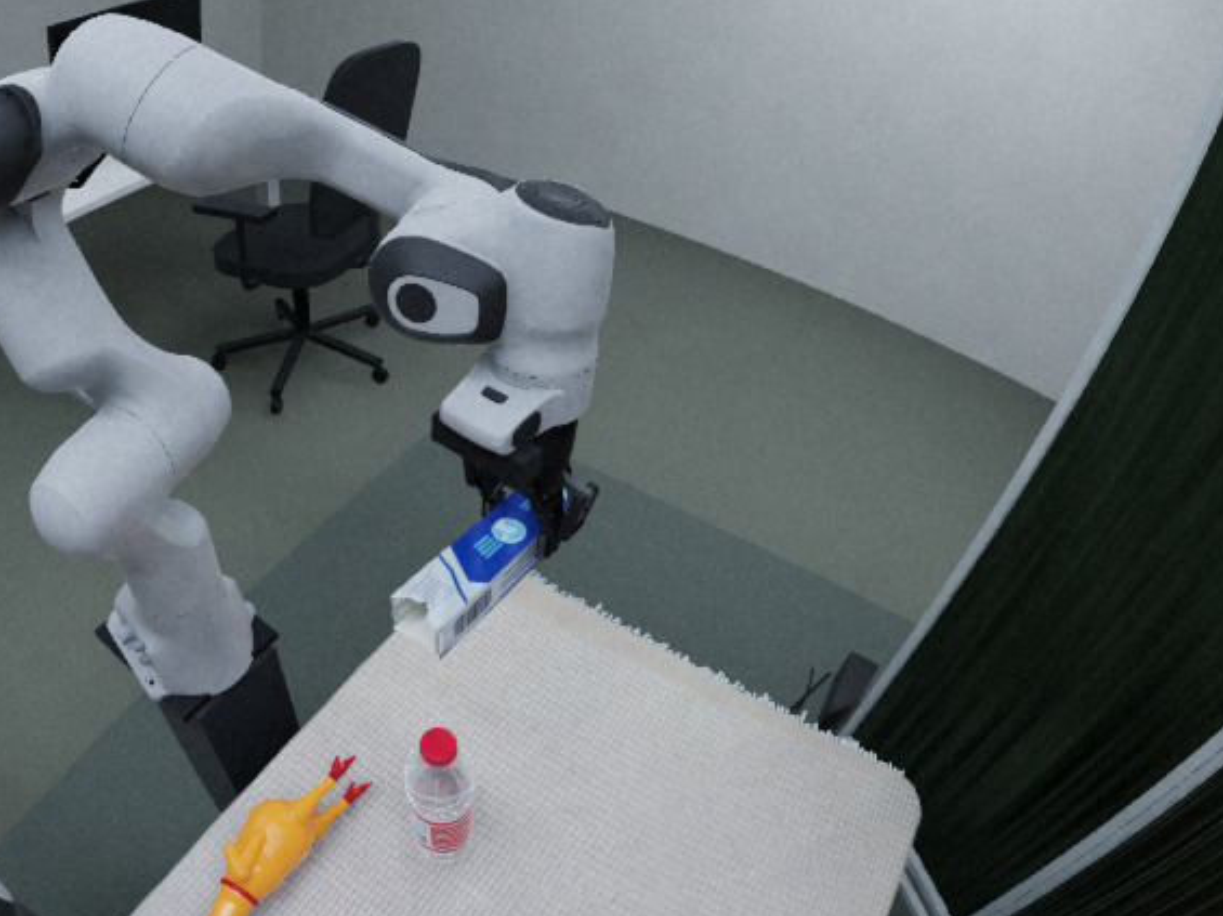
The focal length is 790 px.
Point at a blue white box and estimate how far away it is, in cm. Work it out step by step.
Position in the image: (501, 544)
Edges: (447, 548), (495, 603)
Span in the image = sqrt((495 - 447)^2 + (603 - 548)^2) = 73 px
Real span ≈ 6.7 cm
Depth = focal length * real span / span in the image = 790 * 6.7 / 73 = 72.5 cm
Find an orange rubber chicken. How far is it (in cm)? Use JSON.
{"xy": [293, 830], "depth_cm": 72.4}
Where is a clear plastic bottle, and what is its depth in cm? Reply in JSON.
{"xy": [444, 789], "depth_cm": 67.8}
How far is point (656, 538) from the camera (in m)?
2.223
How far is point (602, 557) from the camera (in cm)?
213.8
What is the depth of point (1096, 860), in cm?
105.1
